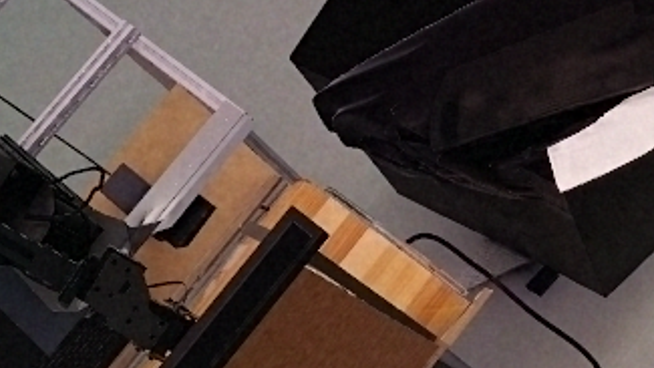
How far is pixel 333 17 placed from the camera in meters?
1.139

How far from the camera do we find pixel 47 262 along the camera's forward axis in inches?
28.28

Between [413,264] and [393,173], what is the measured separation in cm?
50.1

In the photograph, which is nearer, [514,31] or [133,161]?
[514,31]

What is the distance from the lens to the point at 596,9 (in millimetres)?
984

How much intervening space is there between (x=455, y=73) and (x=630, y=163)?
0.245 meters

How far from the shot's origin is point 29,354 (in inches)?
50.36

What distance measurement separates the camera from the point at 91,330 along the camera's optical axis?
4.420 feet

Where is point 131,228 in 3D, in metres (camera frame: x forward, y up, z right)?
(1.038, -0.050, -0.216)

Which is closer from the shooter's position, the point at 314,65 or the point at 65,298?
the point at 65,298

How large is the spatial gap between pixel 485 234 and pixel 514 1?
1.716ft

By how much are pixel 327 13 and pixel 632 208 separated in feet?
1.553

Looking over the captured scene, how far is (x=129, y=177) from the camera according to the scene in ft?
4.938

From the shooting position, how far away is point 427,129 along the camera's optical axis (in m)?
1.002

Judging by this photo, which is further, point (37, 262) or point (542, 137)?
point (542, 137)

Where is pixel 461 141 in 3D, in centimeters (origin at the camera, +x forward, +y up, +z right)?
(97.1, 4.6, 14.6)

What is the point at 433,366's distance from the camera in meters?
0.915
